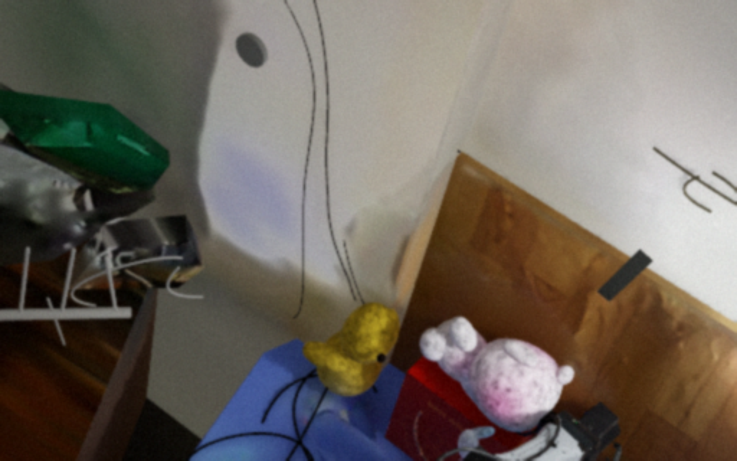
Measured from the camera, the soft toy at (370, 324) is 2.18 metres away.
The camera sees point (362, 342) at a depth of 2.19 metres.
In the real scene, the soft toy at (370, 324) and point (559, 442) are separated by 0.37 metres, point to point.
